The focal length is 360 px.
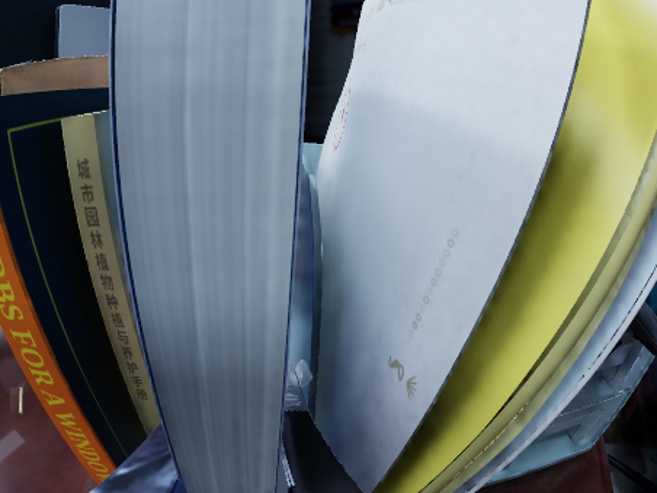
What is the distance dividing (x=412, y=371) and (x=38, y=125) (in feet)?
0.42

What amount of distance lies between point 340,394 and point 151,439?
0.274 feet

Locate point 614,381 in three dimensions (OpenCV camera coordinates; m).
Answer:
(0.204, 0.089, 0.185)

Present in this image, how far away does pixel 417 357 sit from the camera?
0.285 ft

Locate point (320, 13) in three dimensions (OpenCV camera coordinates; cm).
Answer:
(-0.1, -38.1, 50.5)

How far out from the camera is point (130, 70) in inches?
0.97

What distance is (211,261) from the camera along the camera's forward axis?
33 mm

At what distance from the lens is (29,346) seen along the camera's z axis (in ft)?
0.26

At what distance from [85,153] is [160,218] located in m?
0.07

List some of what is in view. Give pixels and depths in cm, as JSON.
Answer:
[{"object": "thick book", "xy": [230, 293], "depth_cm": 3.5}]

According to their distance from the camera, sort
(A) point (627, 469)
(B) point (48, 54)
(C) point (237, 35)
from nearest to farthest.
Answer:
(C) point (237, 35), (B) point (48, 54), (A) point (627, 469)

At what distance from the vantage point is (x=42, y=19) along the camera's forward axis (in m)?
0.49

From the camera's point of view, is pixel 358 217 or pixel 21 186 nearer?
pixel 21 186

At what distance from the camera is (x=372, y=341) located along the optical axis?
0.11 metres

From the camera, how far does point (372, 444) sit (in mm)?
101

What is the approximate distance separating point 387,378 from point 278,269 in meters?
0.08

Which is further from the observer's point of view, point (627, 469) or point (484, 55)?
point (627, 469)

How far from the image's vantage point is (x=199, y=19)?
0.95 inches
